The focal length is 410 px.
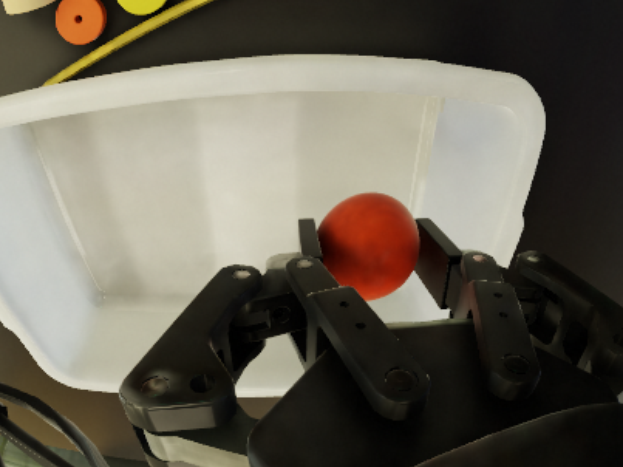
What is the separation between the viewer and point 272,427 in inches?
2.77

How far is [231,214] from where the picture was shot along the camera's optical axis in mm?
327

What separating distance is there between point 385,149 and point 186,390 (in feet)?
0.843

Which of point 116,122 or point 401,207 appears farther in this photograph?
point 116,122

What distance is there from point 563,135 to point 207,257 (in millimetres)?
328

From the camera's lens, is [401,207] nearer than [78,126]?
Yes

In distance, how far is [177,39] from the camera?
23.9 cm

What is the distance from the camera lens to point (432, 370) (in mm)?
85

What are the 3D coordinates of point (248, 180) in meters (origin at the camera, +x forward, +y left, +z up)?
(0.308, 0.048, 0.040)

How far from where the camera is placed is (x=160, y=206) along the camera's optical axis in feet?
1.036

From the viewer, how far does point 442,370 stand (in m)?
0.085

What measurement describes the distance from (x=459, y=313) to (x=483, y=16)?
0.728ft

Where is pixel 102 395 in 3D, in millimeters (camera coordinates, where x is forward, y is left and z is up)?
(531, 308, -242)

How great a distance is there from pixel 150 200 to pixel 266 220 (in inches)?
3.75

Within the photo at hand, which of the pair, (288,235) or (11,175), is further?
(288,235)

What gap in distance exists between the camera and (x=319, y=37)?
248 millimetres

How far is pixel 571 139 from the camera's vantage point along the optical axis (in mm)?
306
